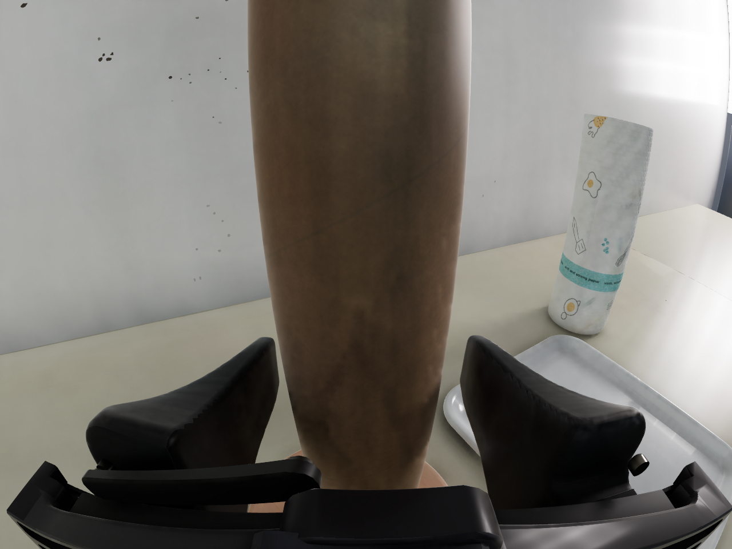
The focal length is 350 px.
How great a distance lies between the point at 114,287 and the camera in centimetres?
34.3

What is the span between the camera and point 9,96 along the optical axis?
0.650 feet

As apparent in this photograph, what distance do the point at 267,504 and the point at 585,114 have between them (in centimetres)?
44.1

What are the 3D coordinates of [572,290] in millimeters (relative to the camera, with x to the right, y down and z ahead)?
(235, 18, 353)

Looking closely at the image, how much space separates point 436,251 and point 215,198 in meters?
0.35

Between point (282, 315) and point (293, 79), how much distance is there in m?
0.05

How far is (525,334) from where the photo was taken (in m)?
0.37

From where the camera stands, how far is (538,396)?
73mm

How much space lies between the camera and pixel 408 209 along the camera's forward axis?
64 millimetres

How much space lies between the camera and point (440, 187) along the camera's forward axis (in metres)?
0.07

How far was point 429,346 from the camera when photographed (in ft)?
0.28

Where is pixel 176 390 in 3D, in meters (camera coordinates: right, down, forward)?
(-0.046, 0.028, 0.074)

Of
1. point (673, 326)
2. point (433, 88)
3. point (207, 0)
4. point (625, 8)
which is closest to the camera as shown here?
point (433, 88)

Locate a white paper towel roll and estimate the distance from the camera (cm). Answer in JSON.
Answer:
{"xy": [603, 174], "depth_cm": 28.7}

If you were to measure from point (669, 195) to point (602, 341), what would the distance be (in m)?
1.14

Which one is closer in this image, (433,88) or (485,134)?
(433,88)

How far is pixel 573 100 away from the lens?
0.54 m

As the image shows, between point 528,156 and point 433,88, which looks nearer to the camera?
point 433,88
